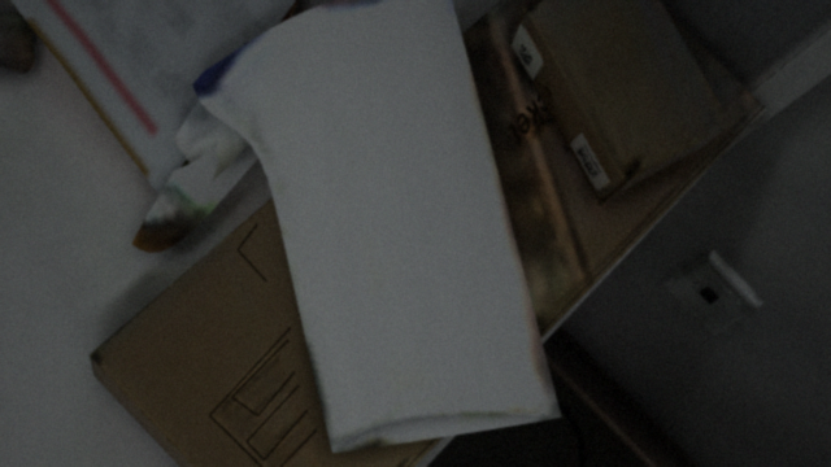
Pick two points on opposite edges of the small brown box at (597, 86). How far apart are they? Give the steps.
Real span ≈ 9.8 cm
Opposite edges: (550, 114), (682, 37)
Span in pixels = sqrt((682 - 550)^2 + (114 - 37)^2) = 153 px
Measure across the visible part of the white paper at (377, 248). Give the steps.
Real span ≈ 28.4 cm
Opposite edges: (313, 7), (428, 439)
Span in pixels = sqrt((428 - 313)^2 + (439 - 7)^2) = 447 px
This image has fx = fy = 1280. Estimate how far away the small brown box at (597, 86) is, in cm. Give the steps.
Depth = focal length * real span / span in pixels = 1280 * 9.8 / 153 = 82.0 cm
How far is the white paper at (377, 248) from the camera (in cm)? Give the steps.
Depth = focal length * real span / span in pixels = 1280 * 28.4 / 447 = 81.3 cm
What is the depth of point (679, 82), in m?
0.82
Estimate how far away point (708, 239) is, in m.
1.19
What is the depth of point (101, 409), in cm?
82.6
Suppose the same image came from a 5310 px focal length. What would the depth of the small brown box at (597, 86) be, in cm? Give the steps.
Depth = focal length * real span / span in pixels = 5310 * 9.8 / 153 = 340.1 cm
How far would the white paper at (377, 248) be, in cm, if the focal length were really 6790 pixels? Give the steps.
Depth = focal length * real span / span in pixels = 6790 * 28.4 / 447 = 431.4 cm
